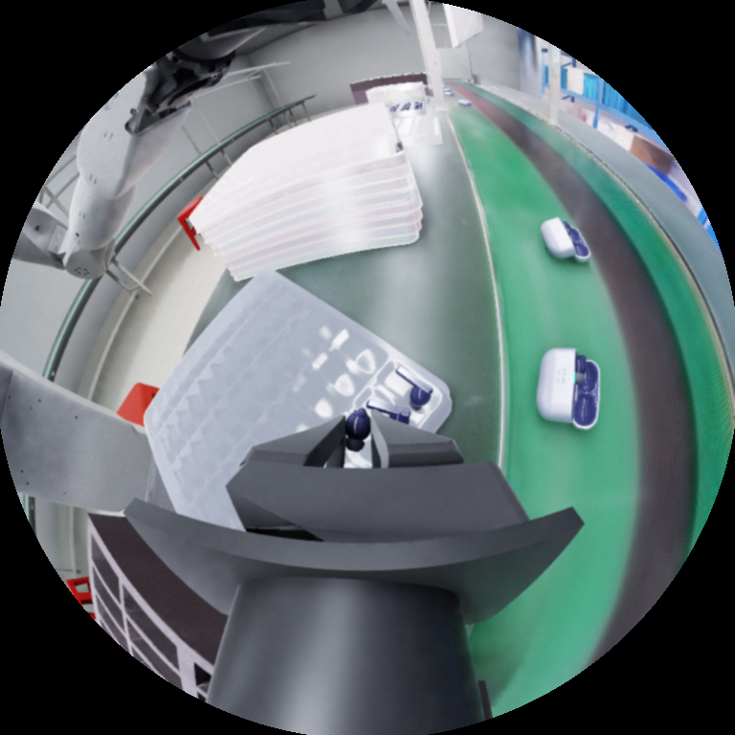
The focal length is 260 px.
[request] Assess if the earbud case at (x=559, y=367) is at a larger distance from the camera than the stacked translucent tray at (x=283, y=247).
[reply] No
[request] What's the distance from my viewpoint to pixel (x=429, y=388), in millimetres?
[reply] 171 millimetres
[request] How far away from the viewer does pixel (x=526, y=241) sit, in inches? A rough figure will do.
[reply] 9 inches
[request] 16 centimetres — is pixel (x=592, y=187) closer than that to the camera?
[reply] No
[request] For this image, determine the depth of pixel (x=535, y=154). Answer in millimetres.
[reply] 338 millimetres
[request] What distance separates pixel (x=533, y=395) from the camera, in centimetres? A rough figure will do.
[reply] 17 centimetres
